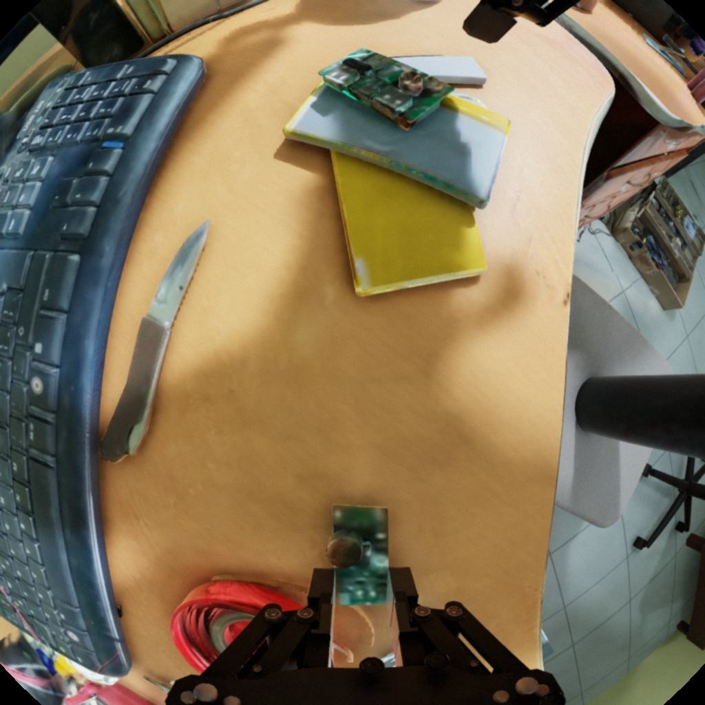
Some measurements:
[INFO] the larger green circuit board at [379, 81] camera range: 4.5 inches
[INFO] point [389, 113] distance from viewpoint: 4.4 inches
[INFO] the small green circuit board at [361, 570] distance from viewpoint: 4.1 inches
[INFO] the office chair at [685, 493] depth from viewpoint: 26.8 inches
